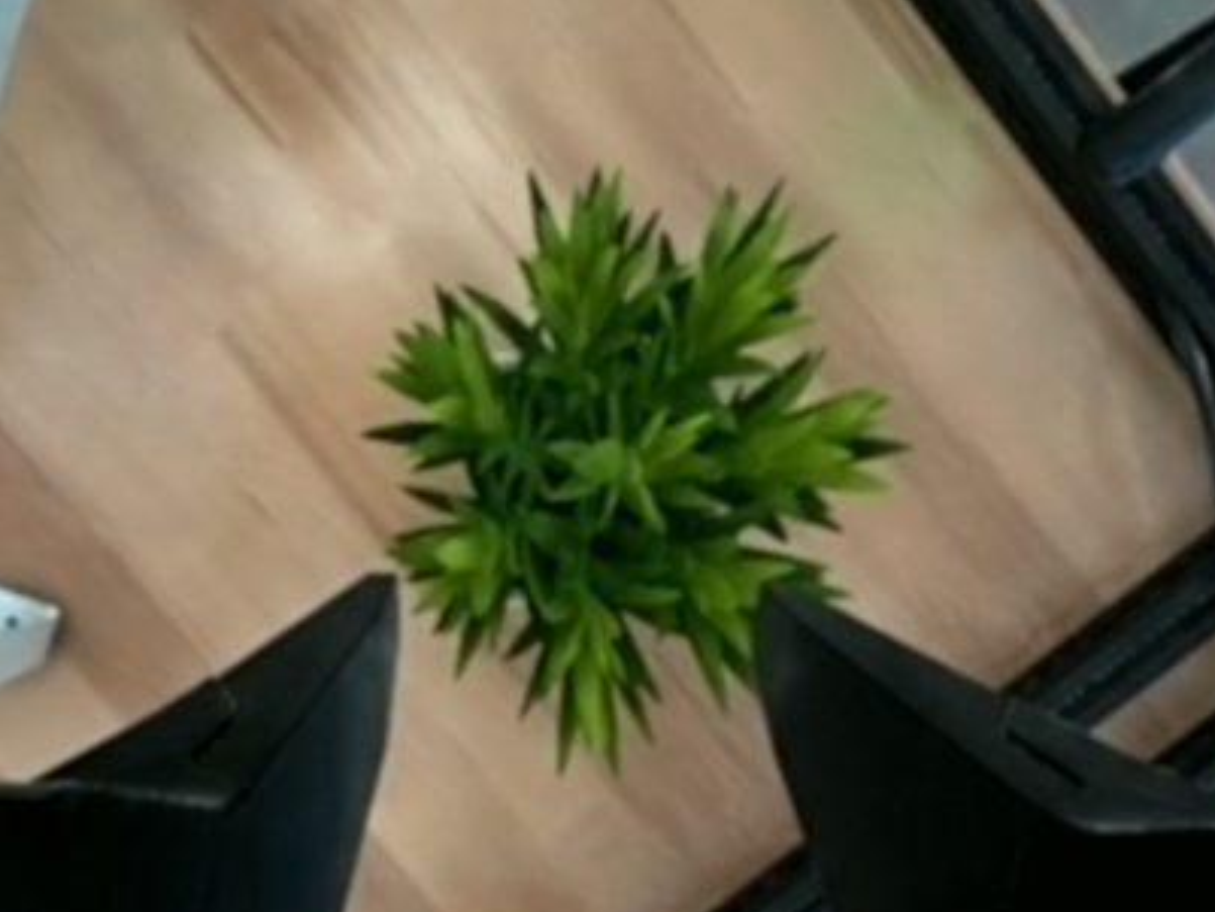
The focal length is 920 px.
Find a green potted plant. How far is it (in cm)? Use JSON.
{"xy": [552, 525], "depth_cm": 23.3}
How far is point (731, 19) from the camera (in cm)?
30.2
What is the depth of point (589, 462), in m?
0.17
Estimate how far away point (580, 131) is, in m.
0.30
